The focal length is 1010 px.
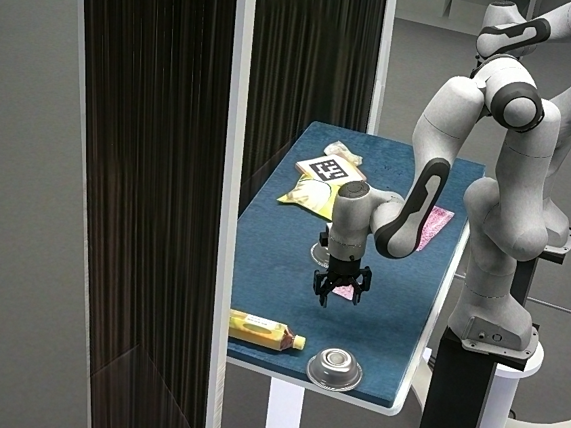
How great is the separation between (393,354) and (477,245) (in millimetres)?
331

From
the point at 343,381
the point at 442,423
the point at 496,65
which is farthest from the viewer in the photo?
the point at 442,423

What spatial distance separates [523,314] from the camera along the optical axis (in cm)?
246.2

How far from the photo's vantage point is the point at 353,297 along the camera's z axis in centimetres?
246.9

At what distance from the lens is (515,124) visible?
6.881 feet

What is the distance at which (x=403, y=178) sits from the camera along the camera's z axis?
312.9 cm

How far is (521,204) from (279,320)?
662mm

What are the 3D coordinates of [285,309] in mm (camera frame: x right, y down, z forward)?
(0, 242, 2538)

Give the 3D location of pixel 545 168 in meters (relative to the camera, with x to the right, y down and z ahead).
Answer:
(0.573, -0.101, 2.230)

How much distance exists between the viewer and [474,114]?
7.052ft

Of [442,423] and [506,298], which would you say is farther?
[442,423]

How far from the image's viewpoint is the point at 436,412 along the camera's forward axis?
2625mm

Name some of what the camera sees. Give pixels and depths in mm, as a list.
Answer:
- crumpled off-white packet (328, 150): 3188 mm
- silver metal bowl (323, 366): 2318 mm
- yellow snack bag (317, 191): 2920 mm
- yellow drink bottle (261, 328): 2383 mm

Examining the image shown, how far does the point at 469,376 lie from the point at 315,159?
92.1 cm

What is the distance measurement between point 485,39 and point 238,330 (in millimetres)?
1077

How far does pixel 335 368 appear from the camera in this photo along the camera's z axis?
231.1cm

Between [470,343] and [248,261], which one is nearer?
[470,343]

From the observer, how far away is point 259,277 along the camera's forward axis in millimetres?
2638
